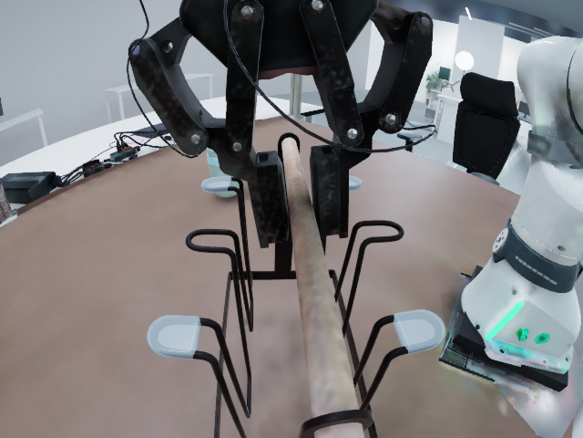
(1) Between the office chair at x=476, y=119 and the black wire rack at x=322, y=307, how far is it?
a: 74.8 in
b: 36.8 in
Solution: a
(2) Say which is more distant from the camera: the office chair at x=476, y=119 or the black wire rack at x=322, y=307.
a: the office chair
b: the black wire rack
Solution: a
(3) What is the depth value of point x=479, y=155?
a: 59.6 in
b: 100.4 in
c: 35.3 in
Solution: a
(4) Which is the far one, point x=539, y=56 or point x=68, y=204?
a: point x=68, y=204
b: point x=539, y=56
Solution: a
